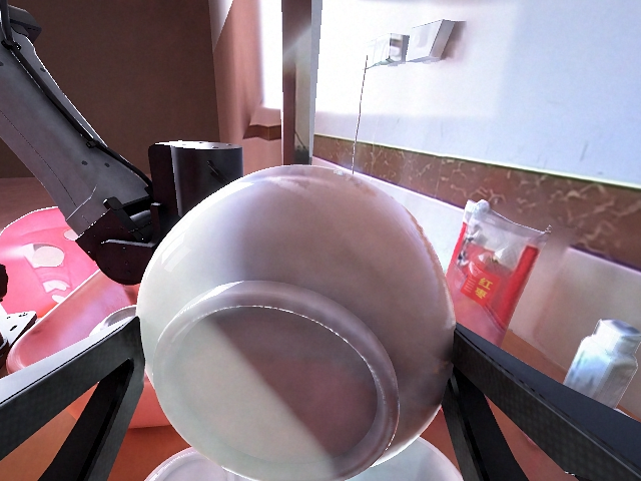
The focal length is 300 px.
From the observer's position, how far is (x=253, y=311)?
0.251 ft

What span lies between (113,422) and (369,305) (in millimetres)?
72

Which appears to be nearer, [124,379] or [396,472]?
[124,379]

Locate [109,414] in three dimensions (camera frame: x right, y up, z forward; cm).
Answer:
(-5.5, -4.6, 7.9)

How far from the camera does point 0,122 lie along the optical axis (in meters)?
0.24

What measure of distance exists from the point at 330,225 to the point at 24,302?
117.4 centimetres

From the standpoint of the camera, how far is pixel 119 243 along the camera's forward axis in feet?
0.83

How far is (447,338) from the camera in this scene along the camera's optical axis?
0.277ft

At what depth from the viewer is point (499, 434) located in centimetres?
8.0

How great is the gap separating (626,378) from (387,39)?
75.3 cm

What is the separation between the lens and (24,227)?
0.86 metres

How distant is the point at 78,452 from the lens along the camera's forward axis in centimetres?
7.2

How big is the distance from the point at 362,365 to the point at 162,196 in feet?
0.78

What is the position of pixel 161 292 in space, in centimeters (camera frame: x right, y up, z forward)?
(-4.4, -1.4, 8.4)

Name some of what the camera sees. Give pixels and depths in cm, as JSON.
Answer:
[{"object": "white bowl", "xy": [262, 294], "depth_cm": 7.0}, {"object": "white wall socket", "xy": [382, 48], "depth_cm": 74.4}]

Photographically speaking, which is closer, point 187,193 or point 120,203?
point 187,193

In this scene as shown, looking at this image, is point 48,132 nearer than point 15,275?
Yes

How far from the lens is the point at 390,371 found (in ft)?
0.24
